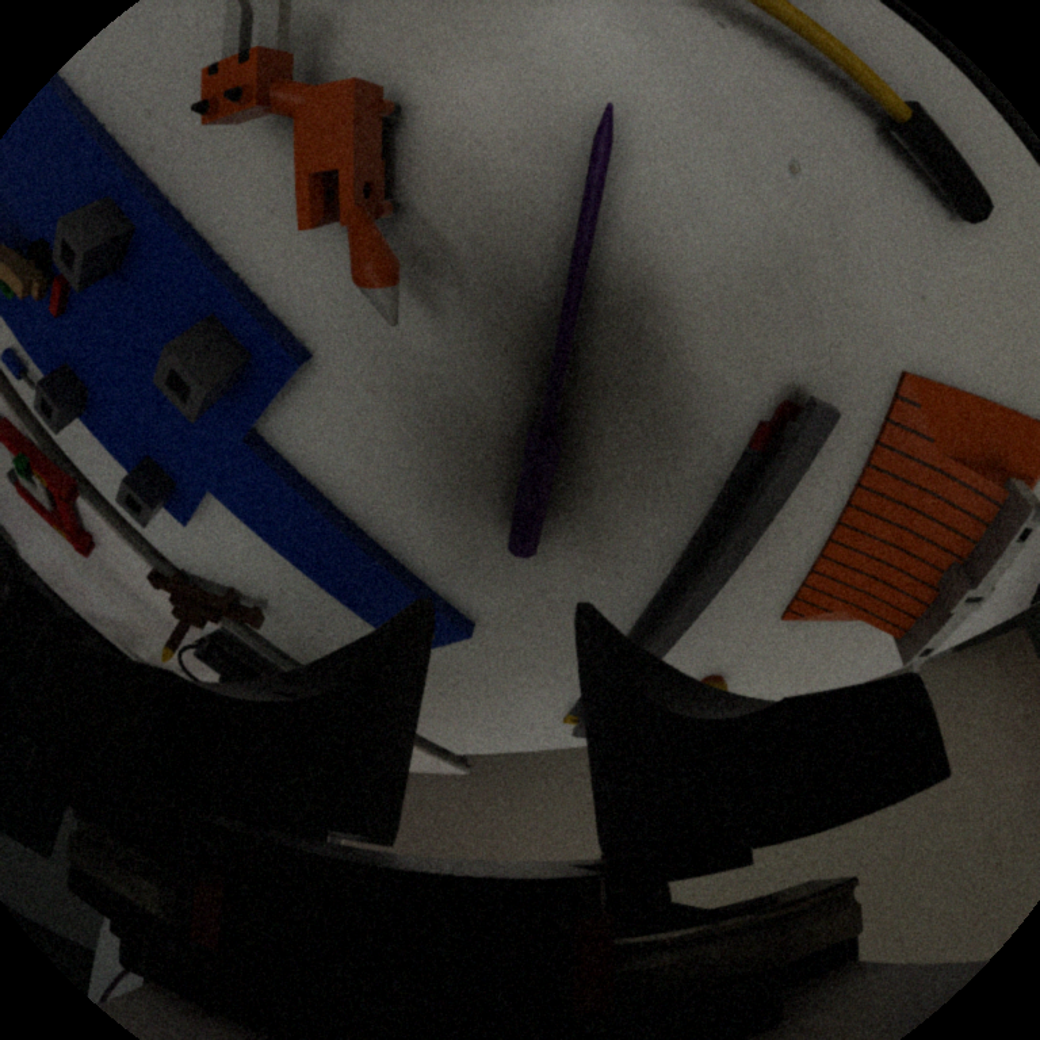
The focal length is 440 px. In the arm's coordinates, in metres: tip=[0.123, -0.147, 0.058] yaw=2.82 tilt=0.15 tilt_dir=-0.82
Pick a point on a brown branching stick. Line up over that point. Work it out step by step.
Brown branching stick: at (197, 615)
Going straight down, the gripper lands at: (526, 482)
Gap right in the image: about -0.264 m
Gap up in the image: about -0.147 m
Image right, in the arm's axes = (cos(yaw), sin(yaw)) = (cos(2.82), sin(2.82)) = (-0.949, 0.316)
Image up, in the arm's axes = (-sin(yaw), cos(yaw)) = (-0.316, -0.949)
Move = gap right * image right + gap up * image up = -0.264 * (-0.949, 0.316) + (-0.147) * (-0.316, -0.949) = (0.297, 0.056) m
New position = tip + move = (0.123, -0.147) + (0.297, 0.056) = (0.420, -0.091) m
Length of the move = sqrt(0.297^2 + 0.056^2) = 0.302 m
Lined up before the move (within 0.02 m)? 0.302 >= 0.02, so no
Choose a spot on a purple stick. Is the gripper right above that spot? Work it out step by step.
Purple stick: at (528, 539)
Going straight down, the gripper lands at: (526, 482)
Gap right in the image: about 0.003 m
Gap up in the image: about -0.031 m
Image right, in the arm's axes = (cos(yaw), sin(yaw)) = (cos(2.82), sin(2.82)) = (-0.949, 0.316)
Image up, in the arm's axes = (-sin(yaw), cos(yaw)) = (-0.316, -0.949)
Move = gap right * image right + gap up * image up = 0.003 * (-0.949, 0.316) + (-0.031) * (-0.316, -0.949) = (0.007, 0.030) m
New position = tip + move = (0.123, -0.147) + (0.007, 0.030) = (0.130, -0.117) m
Length of the move = sqrt(0.007^2 + 0.030^2) = 0.031 m
Lined up (within 0.02 m)? 0.031 >= 0.02, so no
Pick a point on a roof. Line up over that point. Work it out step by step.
Roof: at (930, 504)
Going straight down, the gripper lands at: (526, 482)
Gap right in the image: about 0.192 m
Gap up in the image: about 0.022 m, after correcting for the viewing angle (in raw pixels, the point is below the landing spot)
Image right, in the arm's axes = (cos(yaw), sin(yaw)) = (cos(2.82), sin(2.82)) = (-0.949, 0.316)
Image up, in the arm's axes = (-sin(yaw), cos(yaw)) = (-0.316, -0.949)
Move = gap right * image right + gap up * image up = 0.192 * (-0.949, 0.316) + 0.022 * (-0.316, -0.949) = (-0.189, 0.040) m
New position = tip + move = (0.123, -0.147) + (-0.189, 0.040) = (-0.066, -0.107) m
Length of the move = sqrt((-0.189)^2 + 0.040^2) = 0.193 m
Lined up before the move (within 0.02 m)? 0.193 >= 0.02, so no
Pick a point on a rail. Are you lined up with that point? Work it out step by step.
Rail: at (738, 531)
Going straight down, the gripper lands at: (526, 482)
Gap right in the image: about 0.090 m
Gap up in the image: about -0.005 m
Image right, in the arm's axes = (cos(yaw), sin(yaw)) = (cos(2.82), sin(2.82)) = (-0.949, 0.316)
Image up, in the arm's axes = (-sin(yaw), cos(yaw)) = (-0.316, -0.949)
Move = gap right * image right + gap up * image up = 0.090 * (-0.949, 0.316) + (-0.005) * (-0.316, -0.949) = (-0.084, 0.033) m
New position = tip + move = (0.123, -0.147) + (-0.084, 0.033) = (0.039, -0.114) m
Length of the move = sqrt((-0.084)^2 + 0.033^2) = 0.090 m
Lined up (within 0.02 m)? 0.090 >= 0.02, so no
